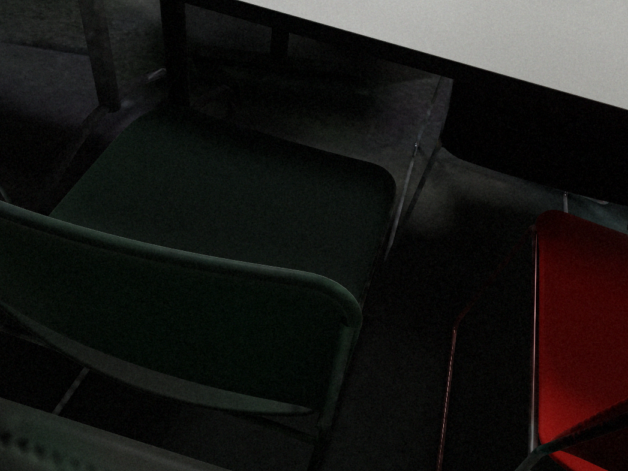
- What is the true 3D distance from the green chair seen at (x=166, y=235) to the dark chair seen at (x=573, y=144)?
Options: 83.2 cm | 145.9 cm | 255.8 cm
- 83.2 cm
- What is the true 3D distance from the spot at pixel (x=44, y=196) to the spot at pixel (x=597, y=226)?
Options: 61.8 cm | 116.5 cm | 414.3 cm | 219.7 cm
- 116.5 cm
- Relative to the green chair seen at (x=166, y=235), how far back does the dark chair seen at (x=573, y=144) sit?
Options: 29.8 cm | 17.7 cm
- 29.8 cm
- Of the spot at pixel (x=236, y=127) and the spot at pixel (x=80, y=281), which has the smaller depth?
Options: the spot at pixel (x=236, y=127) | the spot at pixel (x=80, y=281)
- the spot at pixel (x=80, y=281)
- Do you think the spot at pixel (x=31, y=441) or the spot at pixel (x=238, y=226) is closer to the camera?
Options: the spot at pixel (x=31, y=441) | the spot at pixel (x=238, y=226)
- the spot at pixel (x=31, y=441)
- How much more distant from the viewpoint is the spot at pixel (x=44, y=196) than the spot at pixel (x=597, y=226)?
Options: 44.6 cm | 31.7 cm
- 31.7 cm
